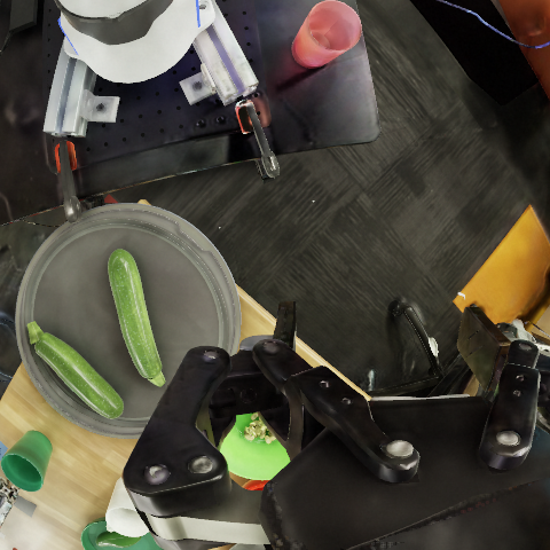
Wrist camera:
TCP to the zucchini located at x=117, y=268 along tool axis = 23.9 centimetres
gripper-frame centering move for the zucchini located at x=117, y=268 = 27.5 centimetres left, 5.6 centimetres down
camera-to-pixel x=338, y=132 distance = 49.3 centimetres
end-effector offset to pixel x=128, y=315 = 26.6 centimetres left, 11.4 centimetres down, 22.9 centimetres forward
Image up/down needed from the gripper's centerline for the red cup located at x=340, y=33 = up
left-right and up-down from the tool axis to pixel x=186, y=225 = 19.5 centimetres left, 1.7 centimetres down
